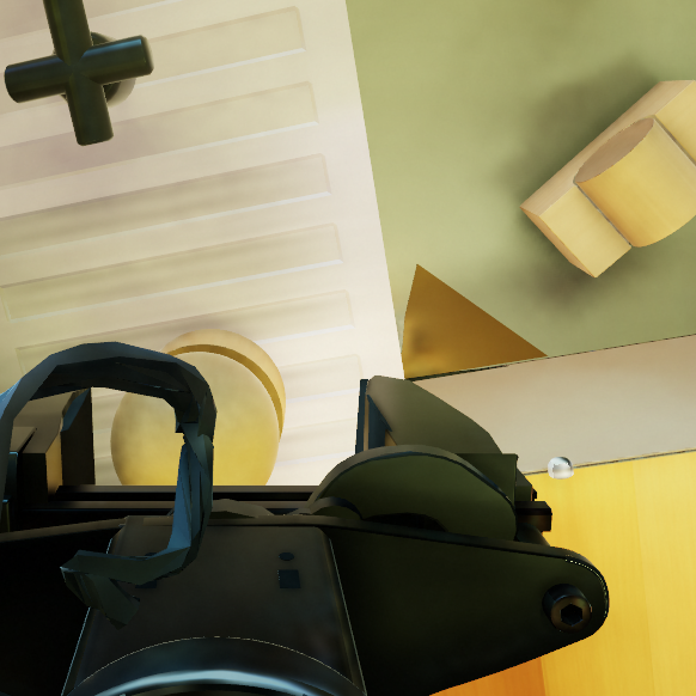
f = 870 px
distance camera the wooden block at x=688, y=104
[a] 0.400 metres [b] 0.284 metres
b
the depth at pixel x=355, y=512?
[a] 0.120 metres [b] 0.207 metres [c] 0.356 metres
a
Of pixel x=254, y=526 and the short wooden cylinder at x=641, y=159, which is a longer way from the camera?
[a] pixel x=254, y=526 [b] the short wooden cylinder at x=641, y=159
b
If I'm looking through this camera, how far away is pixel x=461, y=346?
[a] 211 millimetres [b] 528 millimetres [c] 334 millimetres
c
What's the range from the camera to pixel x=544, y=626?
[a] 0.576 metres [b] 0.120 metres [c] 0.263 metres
b
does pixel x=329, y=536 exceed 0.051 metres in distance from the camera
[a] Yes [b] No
a
